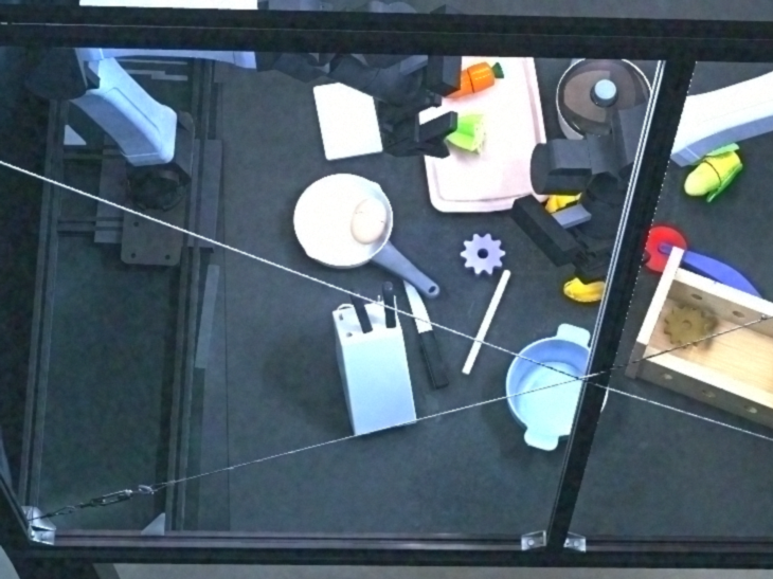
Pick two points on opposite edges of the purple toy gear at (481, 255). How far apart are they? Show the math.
True size ≈ 5.3 cm
Opposite edges: (460, 255), (505, 255)
Size in the image = 505 - 460 = 45 px
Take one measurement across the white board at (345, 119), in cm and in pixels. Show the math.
True size ≈ 6.9 cm
Opposite edges: (319, 124), (375, 114)
Size in the image = √((375 - 319)² + (124 - 114)²) = 57 px
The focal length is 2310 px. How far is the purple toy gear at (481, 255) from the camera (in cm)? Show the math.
Depth = focal length · true size / size in the image = 2310 · 5.3 / 45 = 272.1 cm
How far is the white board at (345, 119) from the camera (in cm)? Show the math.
Depth = focal length · true size / size in the image = 2310 · 6.9 / 57 = 279.6 cm
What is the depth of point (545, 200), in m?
2.79
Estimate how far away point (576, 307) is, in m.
2.76
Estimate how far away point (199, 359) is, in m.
2.71
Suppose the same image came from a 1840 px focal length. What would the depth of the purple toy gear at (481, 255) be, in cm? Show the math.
Depth = focal length · true size / size in the image = 1840 · 5.3 / 45 = 216.7 cm
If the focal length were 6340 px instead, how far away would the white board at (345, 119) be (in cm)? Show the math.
Depth = focal length · true size / size in the image = 6340 · 6.9 / 57 = 767.5 cm
